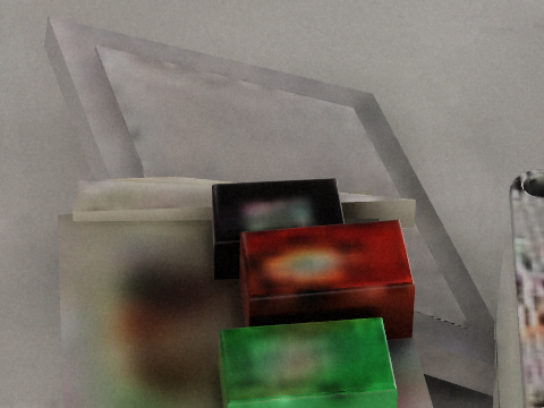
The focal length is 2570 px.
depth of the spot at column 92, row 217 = 0.445 m
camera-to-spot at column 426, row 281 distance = 0.503 m
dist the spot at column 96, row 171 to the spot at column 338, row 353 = 0.121 m
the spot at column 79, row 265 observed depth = 0.435 m
